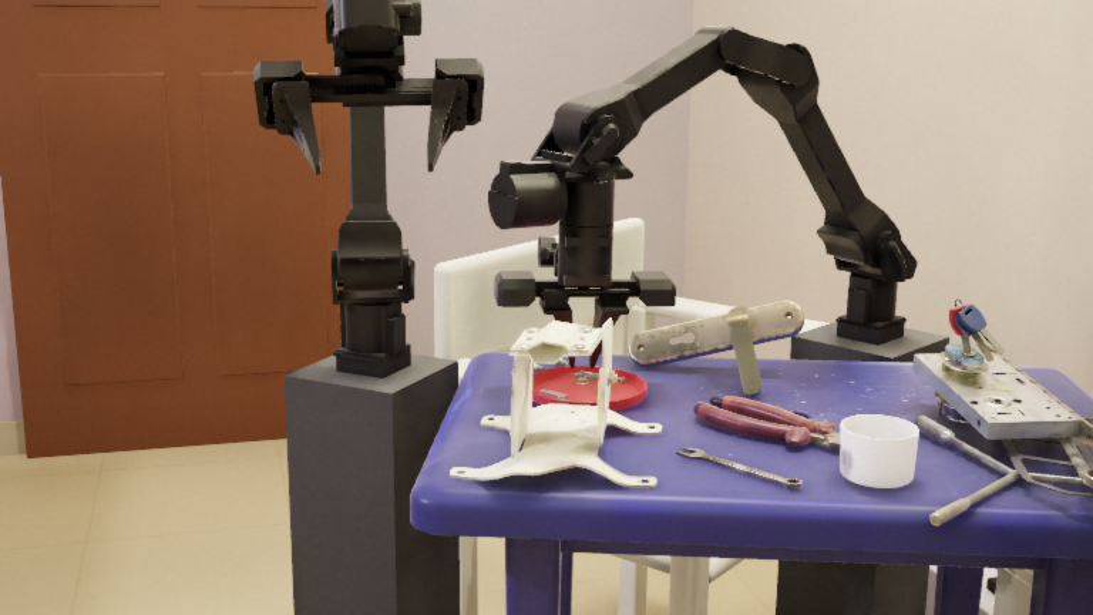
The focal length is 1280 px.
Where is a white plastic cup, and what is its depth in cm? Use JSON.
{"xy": [874, 463], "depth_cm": 108.5}
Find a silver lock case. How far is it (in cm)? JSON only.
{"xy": [971, 389], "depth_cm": 122.1}
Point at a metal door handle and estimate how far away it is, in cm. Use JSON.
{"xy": [763, 318], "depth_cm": 141.2}
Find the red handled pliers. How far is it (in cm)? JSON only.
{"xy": [791, 432], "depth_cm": 119.1}
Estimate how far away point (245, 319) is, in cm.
317.7
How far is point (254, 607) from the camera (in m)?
2.39
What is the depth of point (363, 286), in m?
1.37
